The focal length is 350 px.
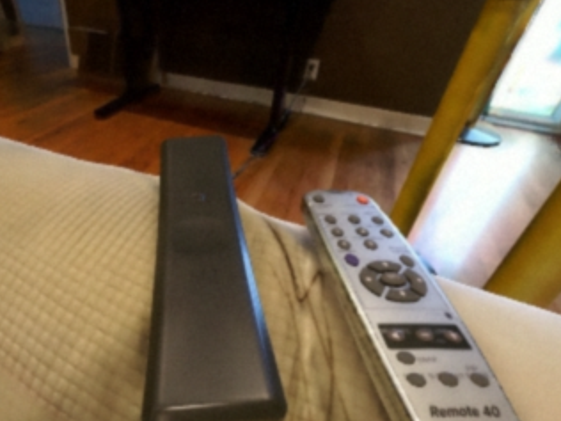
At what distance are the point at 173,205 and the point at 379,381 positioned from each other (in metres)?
0.12

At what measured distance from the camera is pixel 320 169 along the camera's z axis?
5.565ft

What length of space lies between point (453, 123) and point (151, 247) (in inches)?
33.26

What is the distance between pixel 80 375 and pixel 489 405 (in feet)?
0.55

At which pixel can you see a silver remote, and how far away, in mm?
(366, 256), 193 mm

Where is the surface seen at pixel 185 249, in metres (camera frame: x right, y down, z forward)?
(-0.052, 0.018, 0.165)

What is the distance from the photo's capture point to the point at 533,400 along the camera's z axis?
0.599ft

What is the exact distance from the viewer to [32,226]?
0.19 meters

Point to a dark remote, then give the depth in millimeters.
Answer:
[194,169], 217 millimeters

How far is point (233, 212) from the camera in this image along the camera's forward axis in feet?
0.64

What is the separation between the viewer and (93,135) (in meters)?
1.56

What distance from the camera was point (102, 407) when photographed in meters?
0.16

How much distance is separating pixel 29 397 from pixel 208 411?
11.9 cm

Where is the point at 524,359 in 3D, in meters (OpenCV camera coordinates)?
(0.098, 0.064, 0.196)

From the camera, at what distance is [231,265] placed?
0.527 feet

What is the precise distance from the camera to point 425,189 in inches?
38.92
